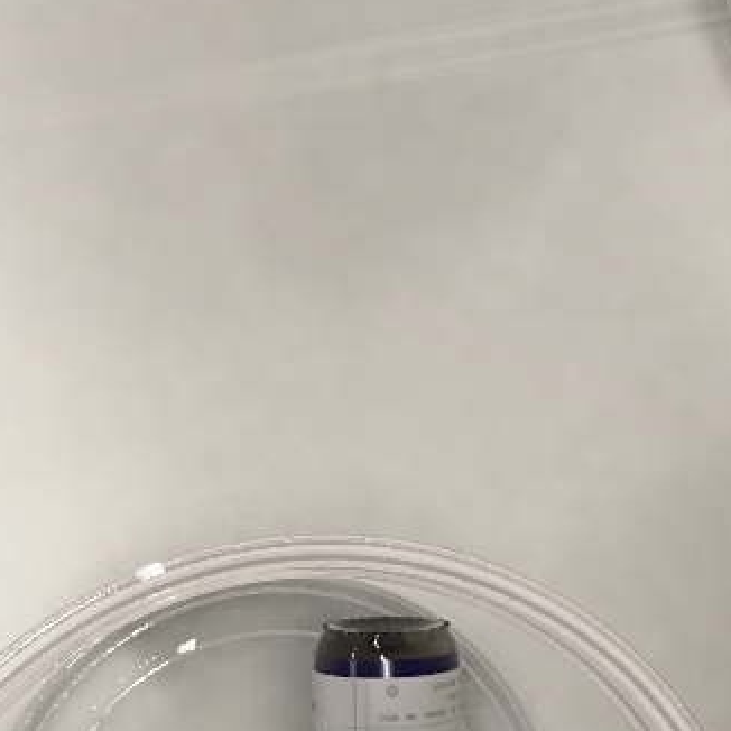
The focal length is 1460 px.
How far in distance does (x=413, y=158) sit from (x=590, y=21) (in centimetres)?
4.0

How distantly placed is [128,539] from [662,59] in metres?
0.125

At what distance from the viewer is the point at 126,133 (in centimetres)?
24.6

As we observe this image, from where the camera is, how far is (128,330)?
24.5cm

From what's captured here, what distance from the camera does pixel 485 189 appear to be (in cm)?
25.5

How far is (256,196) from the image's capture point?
0.249 meters

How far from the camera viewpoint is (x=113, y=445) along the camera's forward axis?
0.243 metres

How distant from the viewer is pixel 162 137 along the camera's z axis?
0.247 metres

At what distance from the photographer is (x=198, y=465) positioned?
0.245 meters

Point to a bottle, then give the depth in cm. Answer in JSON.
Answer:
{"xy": [364, 676], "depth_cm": 22.4}

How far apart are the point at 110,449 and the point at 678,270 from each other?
104mm

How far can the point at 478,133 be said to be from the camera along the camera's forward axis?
0.838 feet

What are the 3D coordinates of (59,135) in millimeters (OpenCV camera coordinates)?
(-49, -37, 245)

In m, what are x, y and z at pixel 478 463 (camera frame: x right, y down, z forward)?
(0.020, 0.017, 0.253)
